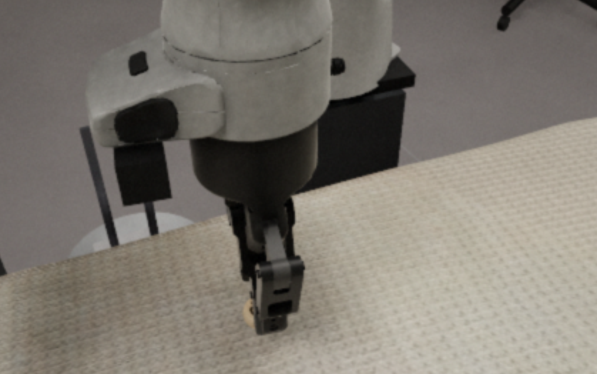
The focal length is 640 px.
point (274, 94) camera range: 30.6 centimetres
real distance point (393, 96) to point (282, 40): 43.2 centimetres
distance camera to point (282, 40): 29.1 centimetres
